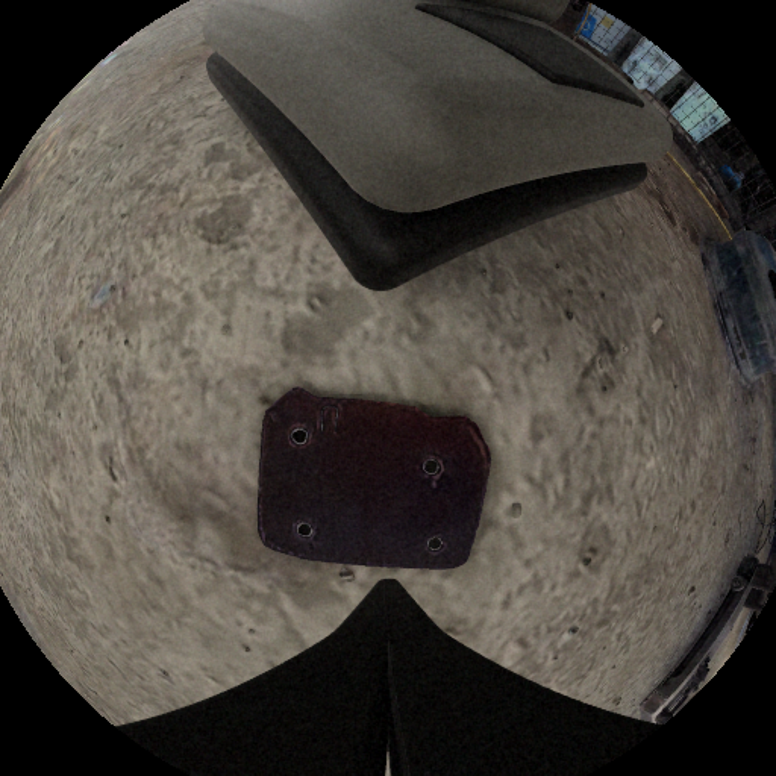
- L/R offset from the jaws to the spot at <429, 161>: right by 1.8 centimeters
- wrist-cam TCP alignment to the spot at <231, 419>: left by 14.3 centimeters, then up by 2.6 centimeters
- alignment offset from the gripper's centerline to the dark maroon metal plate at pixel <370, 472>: left by 1.5 centimeters, then down by 1.8 centimeters
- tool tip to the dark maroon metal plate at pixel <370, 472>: 18.8 centimeters
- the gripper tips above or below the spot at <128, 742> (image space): above
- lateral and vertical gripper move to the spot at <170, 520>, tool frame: left by 21.9 centimeters, then down by 8.0 centimeters
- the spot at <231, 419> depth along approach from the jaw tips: 18.5 centimeters
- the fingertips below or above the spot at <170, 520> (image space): below
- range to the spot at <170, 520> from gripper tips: 28.6 centimeters
